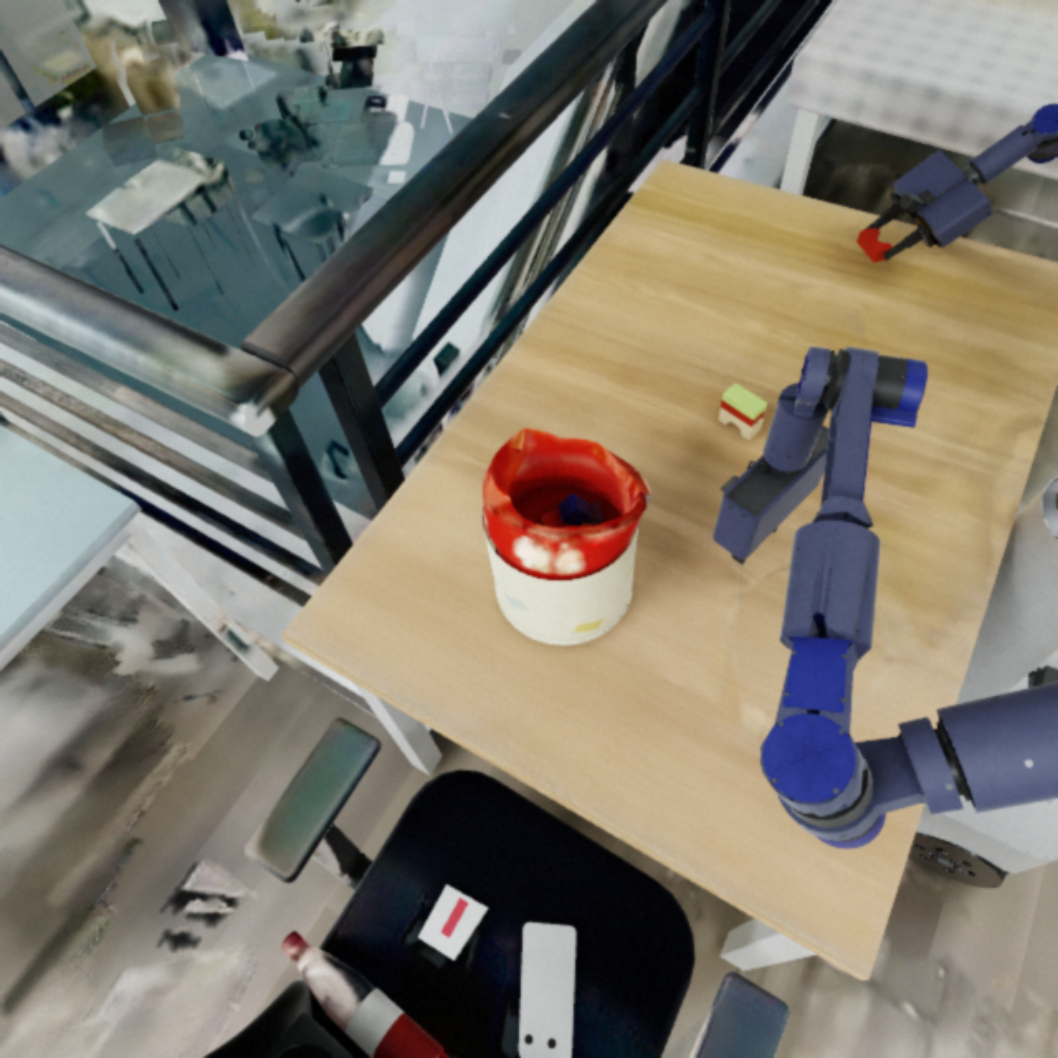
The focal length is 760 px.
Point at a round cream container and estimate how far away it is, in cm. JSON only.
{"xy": [546, 574], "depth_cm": 87.3}
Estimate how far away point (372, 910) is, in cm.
113.6
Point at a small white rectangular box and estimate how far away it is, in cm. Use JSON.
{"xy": [440, 928], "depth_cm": 111.1}
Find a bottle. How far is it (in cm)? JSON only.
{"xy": [356, 1010], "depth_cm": 101.1}
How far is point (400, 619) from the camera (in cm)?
105.0
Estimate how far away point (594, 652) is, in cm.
100.6
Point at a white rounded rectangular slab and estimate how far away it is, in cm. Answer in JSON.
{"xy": [548, 1037], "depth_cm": 103.3}
